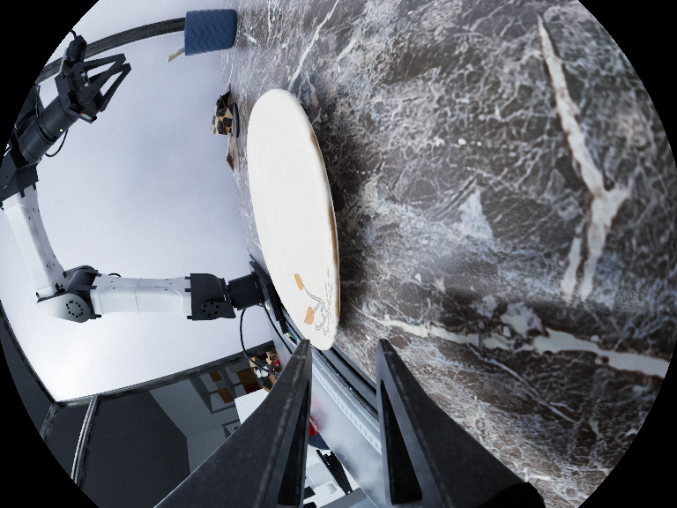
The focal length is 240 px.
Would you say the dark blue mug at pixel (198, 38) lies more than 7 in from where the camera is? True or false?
True

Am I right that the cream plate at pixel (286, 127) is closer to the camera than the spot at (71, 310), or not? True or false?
True

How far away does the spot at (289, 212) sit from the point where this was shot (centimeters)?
19.1 cm

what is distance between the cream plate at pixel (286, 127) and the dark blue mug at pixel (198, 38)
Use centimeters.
32.3 cm

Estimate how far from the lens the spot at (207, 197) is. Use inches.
21.3 in

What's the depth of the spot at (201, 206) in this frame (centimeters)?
53.6 cm

